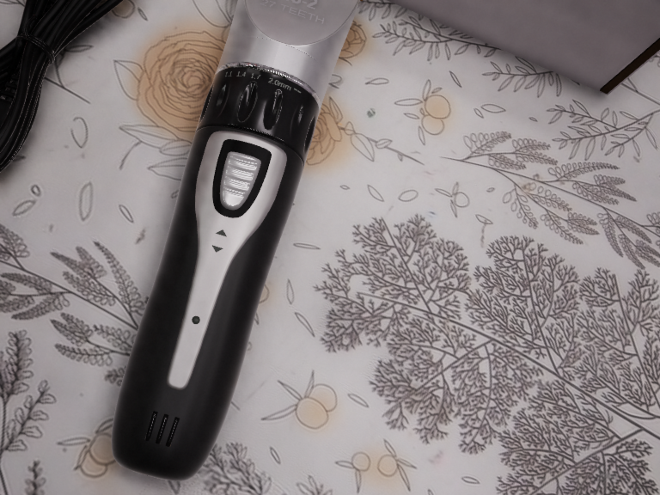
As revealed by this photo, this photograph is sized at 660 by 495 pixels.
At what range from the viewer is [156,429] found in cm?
20.9

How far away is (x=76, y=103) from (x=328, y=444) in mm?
143

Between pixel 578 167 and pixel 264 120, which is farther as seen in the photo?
pixel 578 167

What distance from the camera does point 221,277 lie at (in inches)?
8.52

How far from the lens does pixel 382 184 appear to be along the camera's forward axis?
0.276m

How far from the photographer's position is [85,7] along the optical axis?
10.03 inches

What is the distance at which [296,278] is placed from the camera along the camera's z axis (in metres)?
0.262

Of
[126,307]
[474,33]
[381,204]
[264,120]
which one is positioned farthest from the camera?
[474,33]

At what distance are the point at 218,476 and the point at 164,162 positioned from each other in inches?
4.16

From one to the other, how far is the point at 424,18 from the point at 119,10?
113 millimetres

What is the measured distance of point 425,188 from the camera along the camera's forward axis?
27.8 centimetres

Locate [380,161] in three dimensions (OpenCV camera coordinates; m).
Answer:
(0.018, -0.031, 0.278)

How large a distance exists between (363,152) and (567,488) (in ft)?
0.445

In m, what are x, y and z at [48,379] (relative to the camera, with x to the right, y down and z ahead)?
(-0.088, 0.041, 0.240)

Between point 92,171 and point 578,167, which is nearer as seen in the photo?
point 92,171

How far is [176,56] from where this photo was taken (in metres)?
0.274

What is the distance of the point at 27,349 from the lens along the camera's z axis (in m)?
0.241
